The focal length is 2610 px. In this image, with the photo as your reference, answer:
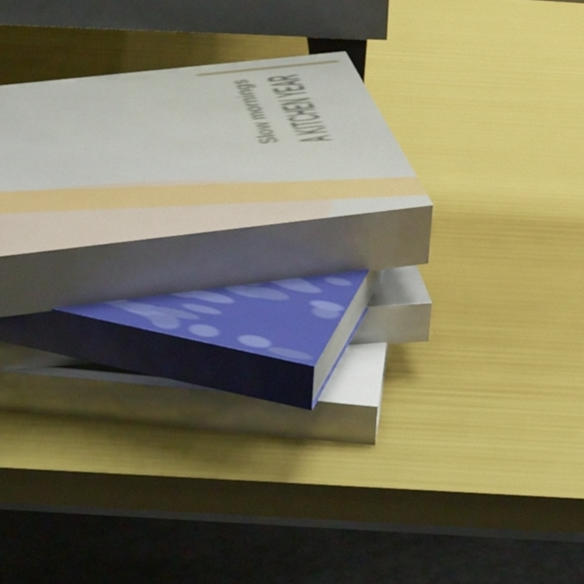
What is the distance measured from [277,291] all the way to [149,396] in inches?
3.01

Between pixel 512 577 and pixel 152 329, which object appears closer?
pixel 152 329

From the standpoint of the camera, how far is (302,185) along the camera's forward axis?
119.6cm

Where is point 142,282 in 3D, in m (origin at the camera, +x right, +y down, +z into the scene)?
(-0.067, -0.004, 1.164)

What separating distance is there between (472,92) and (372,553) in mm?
879

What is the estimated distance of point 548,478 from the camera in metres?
1.177

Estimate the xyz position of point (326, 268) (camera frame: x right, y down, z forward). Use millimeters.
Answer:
(16, -11, 1189)

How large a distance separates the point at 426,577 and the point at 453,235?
3.134 ft

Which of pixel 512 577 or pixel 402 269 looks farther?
pixel 512 577

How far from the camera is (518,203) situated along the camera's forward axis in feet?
4.520

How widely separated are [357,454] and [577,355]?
0.452 feet

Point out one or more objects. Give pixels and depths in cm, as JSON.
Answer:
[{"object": "blue book", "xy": [294, 345], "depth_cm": 114.2}, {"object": "light grey book", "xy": [48, 231], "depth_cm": 115.4}]

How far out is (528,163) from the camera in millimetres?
1413

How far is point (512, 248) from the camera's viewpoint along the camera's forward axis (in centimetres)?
133.9

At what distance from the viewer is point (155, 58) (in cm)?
149.5

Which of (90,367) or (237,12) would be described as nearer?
(90,367)

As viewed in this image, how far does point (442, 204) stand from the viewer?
4.505ft

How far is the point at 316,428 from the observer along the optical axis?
119.1 cm
